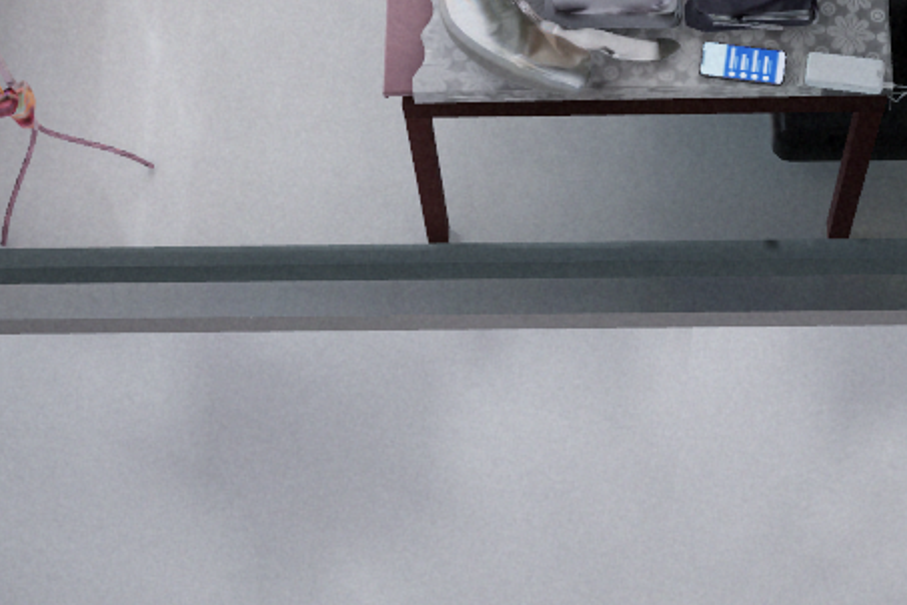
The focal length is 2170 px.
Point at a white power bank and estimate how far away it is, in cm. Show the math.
Pixel: (853, 75)
Edges: (807, 68), (882, 77)
Size in the image = sqrt((882 - 807)**2 + (77 - 68)**2) = 76 px
Actual size ~ 14.8 cm
Distance = focal length * actual size / size in the image = 2170 * 14.8 / 76 = 422.6 cm
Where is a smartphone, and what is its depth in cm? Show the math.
Pixel: (755, 65)
Edges: (700, 58), (784, 68)
Size in the image = sqrt((784 - 700)**2 + (68 - 58)**2) = 85 px
Actual size ~ 16.6 cm
Distance = focal length * actual size / size in the image = 2170 * 16.6 / 85 = 423.8 cm
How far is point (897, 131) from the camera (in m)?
4.883
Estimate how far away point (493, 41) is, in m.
4.221
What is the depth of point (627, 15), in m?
4.291
